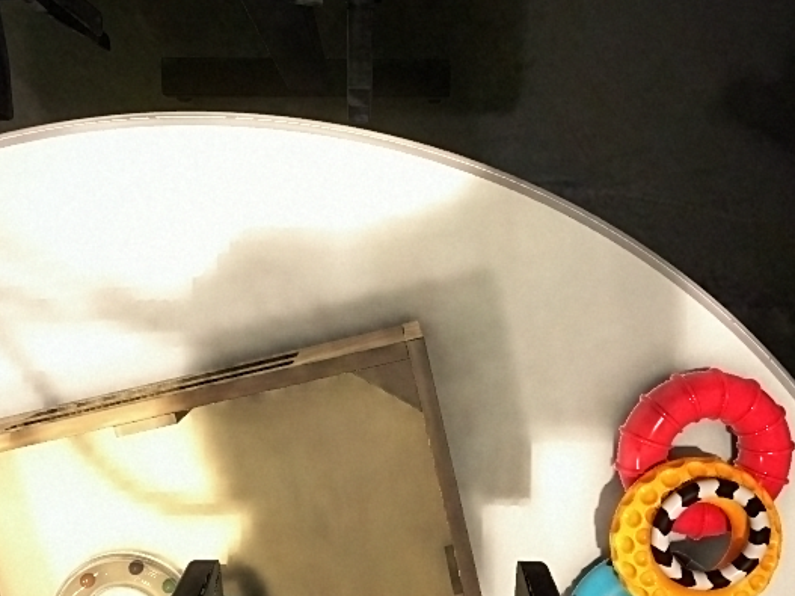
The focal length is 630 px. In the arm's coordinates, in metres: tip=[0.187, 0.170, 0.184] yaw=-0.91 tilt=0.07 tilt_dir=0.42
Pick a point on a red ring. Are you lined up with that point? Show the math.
Red ring: pixel (744, 414)
Spot straight below the gripper: (372, 391)
Offset right in the image ≈ 0.197 m
Offset up in the image ≈ -0.009 m
Image right, in the arm's axes = (cos(yaw), sin(yaw)) = (cos(-0.91), sin(-0.91)) = (0.614, -0.790)
Image up, in the arm's axes = (-sin(yaw), cos(yaw)) = (0.790, 0.614)
Move = offset right × image right + offset up × image up = 0.197 × (0.614, -0.790) + (-0.009) × (0.790, 0.614) = (0.114, -0.161) m
Target = tip + move = (0.187, 0.170) + (0.114, -0.161) = (0.301, 0.009) m
Distance to move = √(0.114² + (-0.161)²) = 0.197 m
Lined up (within 0.02 m)? 0.197 ≥ 0.02, so no
